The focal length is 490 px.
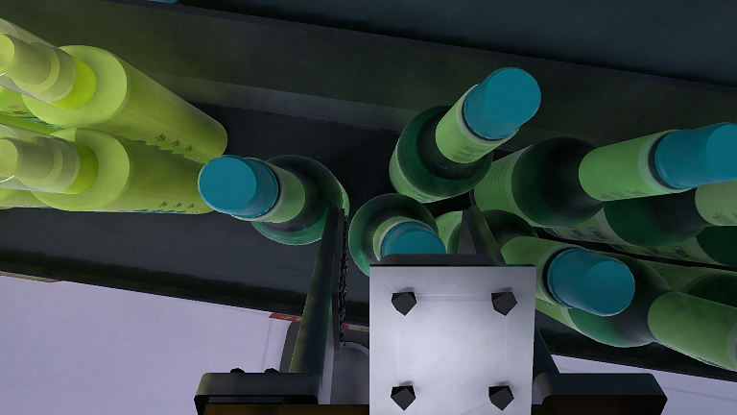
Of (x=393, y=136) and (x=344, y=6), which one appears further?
(x=393, y=136)

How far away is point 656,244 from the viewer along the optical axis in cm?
25.2

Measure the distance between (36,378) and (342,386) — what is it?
111.9 centimetres

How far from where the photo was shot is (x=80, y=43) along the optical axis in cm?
27.2

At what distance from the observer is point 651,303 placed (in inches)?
8.39

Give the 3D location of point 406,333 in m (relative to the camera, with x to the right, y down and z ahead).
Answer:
(0.006, 0.021, 0.081)

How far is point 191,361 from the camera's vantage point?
163.8 cm

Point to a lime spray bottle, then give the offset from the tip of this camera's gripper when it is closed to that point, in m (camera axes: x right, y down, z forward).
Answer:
(164, 180), offset (-0.121, -0.025, 0.064)

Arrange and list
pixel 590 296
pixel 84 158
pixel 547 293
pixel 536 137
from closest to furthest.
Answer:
pixel 590 296
pixel 547 293
pixel 84 158
pixel 536 137

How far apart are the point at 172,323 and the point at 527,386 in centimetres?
173.7

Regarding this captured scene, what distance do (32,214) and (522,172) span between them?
364mm

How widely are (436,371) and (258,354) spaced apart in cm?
166.9

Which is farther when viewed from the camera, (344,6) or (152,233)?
(152,233)

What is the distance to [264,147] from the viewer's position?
0.384 m

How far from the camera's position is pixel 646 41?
19.2 cm

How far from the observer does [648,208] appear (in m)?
0.240

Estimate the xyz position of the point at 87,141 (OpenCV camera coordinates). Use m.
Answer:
(-0.126, -0.029, 0.221)

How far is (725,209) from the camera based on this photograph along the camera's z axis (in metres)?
0.197
